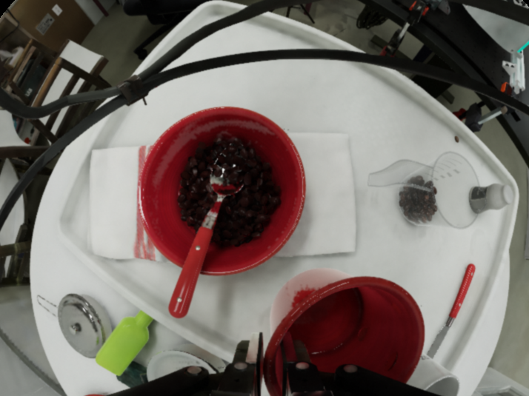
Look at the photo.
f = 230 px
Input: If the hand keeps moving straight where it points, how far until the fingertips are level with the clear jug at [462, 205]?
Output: Estimated 84mm.
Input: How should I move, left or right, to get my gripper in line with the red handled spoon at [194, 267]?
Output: From what I can see, left.
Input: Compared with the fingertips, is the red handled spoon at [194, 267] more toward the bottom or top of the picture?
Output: The red handled spoon at [194, 267] is nearer the top of the picture than the fingertips.
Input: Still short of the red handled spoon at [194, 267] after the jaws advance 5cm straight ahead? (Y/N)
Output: Y
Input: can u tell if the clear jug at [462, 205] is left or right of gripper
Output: Right, as far as I can tell.
